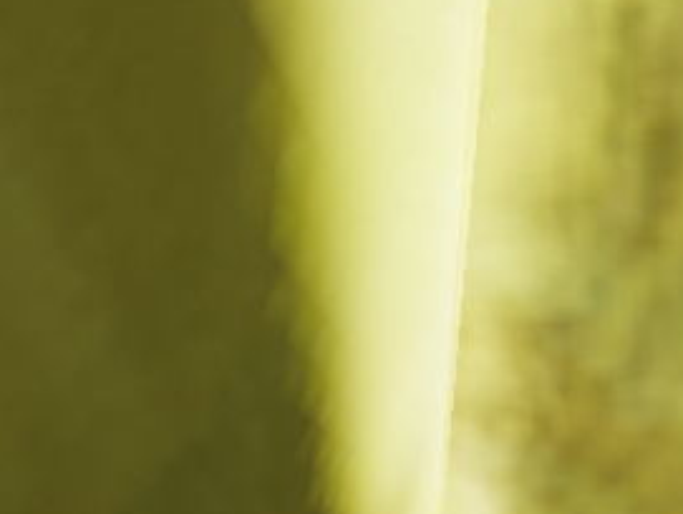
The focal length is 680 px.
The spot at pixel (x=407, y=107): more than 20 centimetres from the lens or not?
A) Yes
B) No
A)
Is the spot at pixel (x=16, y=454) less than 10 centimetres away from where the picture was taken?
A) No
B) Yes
A)
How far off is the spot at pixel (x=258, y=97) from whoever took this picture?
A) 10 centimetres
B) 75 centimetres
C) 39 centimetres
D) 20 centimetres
D)
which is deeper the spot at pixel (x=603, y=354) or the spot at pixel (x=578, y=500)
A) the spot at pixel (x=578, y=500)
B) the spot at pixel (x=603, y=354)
A)
